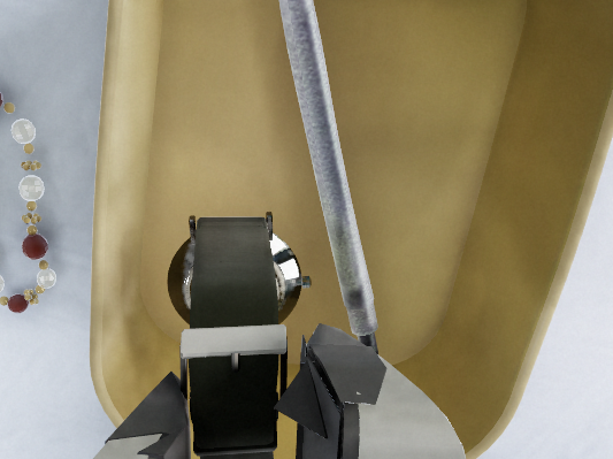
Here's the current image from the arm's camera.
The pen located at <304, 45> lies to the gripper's right.
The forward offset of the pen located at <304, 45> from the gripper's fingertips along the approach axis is 8 cm.
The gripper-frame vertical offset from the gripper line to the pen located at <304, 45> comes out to 6 cm up.
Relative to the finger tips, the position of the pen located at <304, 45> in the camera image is higher.
